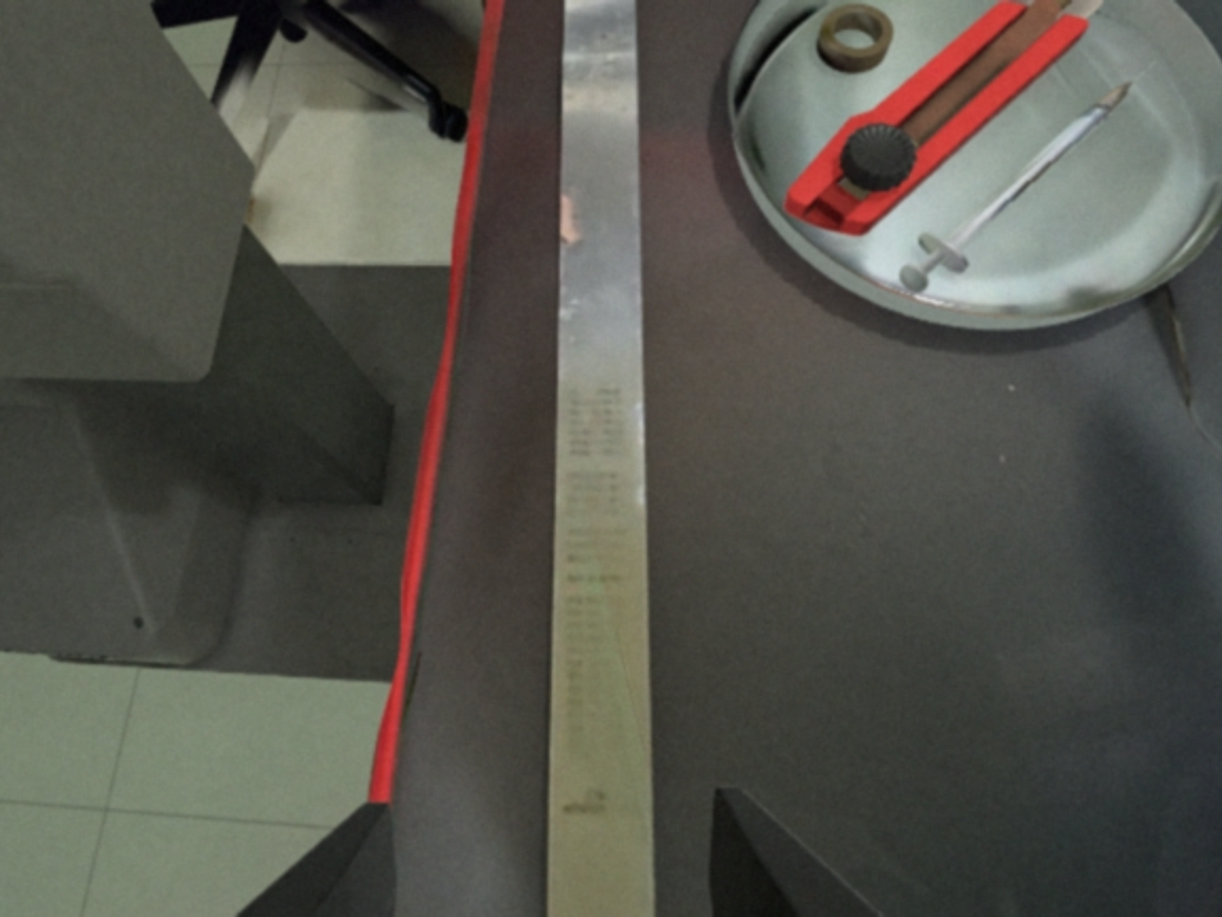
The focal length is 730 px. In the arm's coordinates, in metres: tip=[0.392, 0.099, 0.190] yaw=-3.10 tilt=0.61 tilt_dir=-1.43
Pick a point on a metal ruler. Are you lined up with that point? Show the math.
Metal ruler: at (618, 705)
Where the gripper would land if lowered straight down: (589, 764)
Error right in the picture ~ 0.008 m
Error up in the picture ~ 0.014 m
Picture right, in the arm's axes = (cos(yaw), sin(yaw)) = (cos(-3.10), sin(-3.10)) = (-0.999, -0.042)
Picture up, in the arm's axes = (-sin(yaw), cos(yaw)) = (0.042, -0.999)
Move = error right * picture right + error up * picture up = 0.008 * (-0.999, -0.042) + 0.014 * (0.042, -0.999) = (-0.007, -0.014) m
Goal = tip + move = (0.392, 0.099) + (-0.007, -0.014) = (0.385, 0.085) m
Distance to move = sqrt((-0.007)**2 + (-0.014)**2) = 0.016 m
Lined up (within 0.02 m)? 0.016 < 0.02, so yes
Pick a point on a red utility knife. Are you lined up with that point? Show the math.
Red utility knife: at (883, 164)
Where the gripper would land if lowered straight down: (589, 764)
Error right in the picture ~ 0.091 m
Error up in the picture ~ 0.167 m
Picture right, in the arm's axes = (cos(yaw), sin(yaw)) = (cos(-3.10), sin(-3.10)) = (-0.999, -0.042)
Picture up, in the arm's axes = (-sin(yaw), cos(yaw)) = (0.042, -0.999)
Move = error right * picture right + error up * picture up = 0.091 * (-0.999, -0.042) + 0.167 * (0.042, -0.999) = (-0.084, -0.171) m
Goal = tip + move = (0.392, 0.099) + (-0.084, -0.171) = (0.308, -0.072) m
Distance to move = sqrt((-0.084)**2 + (-0.171)**2) = 0.191 m
Lined up (within 0.02 m)? 0.191 >= 0.02, so no
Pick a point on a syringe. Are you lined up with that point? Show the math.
Syringe: at (951, 243)
Where the gripper would land if lowered straight down: (589, 764)
Error right in the picture ~ 0.111 m
Error up in the picture ~ 0.146 m
Picture right, in the arm's axes = (cos(yaw), sin(yaw)) = (cos(-3.10), sin(-3.10)) = (-0.999, -0.042)
Picture up, in the arm's axes = (-sin(yaw), cos(yaw)) = (0.042, -0.999)
Move = error right * picture right + error up * picture up = 0.111 * (-0.999, -0.042) + 0.146 * (0.042, -0.999) = (-0.105, -0.151) m
Goal = tip + move = (0.392, 0.099) + (-0.105, -0.151) = (0.287, -0.052) m
Distance to move = sqrt((-0.105)**2 + (-0.151)**2) = 0.184 m
Lined up (within 0.02 m)? 0.184 >= 0.02, so no
